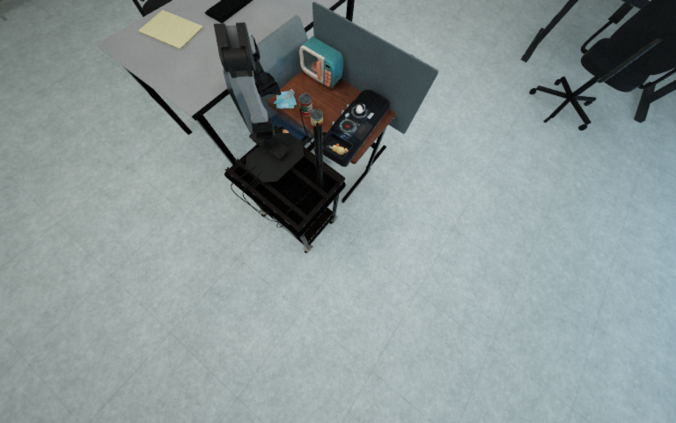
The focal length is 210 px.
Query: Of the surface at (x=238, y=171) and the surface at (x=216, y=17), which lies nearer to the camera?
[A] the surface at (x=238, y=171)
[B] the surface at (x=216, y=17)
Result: A
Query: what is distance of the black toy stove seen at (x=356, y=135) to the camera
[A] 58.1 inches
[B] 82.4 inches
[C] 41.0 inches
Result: C
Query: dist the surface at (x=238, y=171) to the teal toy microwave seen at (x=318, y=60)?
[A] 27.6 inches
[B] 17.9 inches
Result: A
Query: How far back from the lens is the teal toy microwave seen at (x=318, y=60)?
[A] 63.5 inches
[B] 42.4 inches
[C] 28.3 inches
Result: B
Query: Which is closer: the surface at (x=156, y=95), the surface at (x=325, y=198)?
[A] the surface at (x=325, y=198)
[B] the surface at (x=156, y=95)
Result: A
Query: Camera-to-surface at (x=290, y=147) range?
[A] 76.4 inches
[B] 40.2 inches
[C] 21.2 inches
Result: B
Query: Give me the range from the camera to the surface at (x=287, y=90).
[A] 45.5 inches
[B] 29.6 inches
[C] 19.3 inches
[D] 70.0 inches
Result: A
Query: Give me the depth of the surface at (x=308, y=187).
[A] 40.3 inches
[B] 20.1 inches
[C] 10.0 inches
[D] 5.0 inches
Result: A
